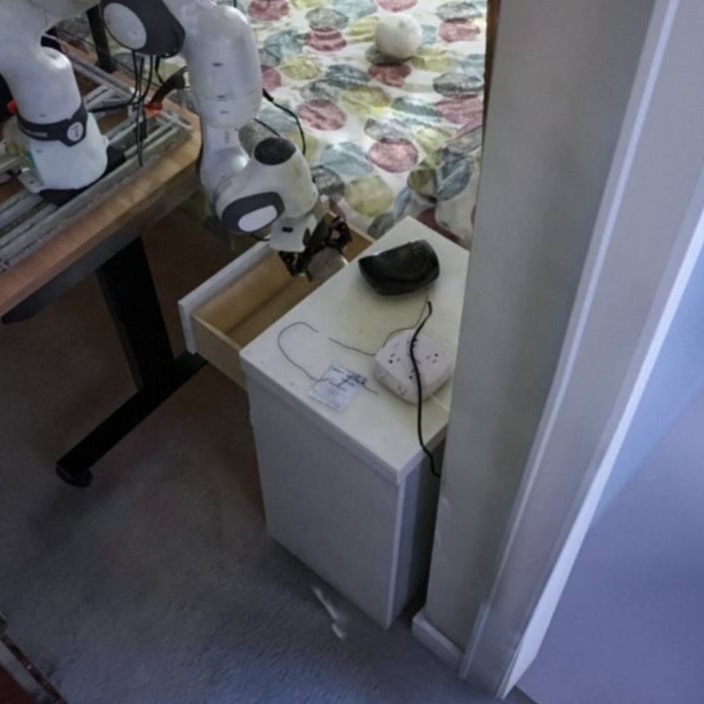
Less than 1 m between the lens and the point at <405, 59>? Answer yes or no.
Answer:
No
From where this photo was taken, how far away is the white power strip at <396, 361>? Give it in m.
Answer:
1.51
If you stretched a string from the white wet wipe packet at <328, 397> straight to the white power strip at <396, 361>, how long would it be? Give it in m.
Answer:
0.13
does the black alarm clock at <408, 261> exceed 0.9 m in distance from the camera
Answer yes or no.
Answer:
Yes
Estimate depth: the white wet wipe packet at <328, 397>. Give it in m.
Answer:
1.51
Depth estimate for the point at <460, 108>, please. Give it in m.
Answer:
2.32
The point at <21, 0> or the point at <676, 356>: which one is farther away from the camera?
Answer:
point at <676, 356>
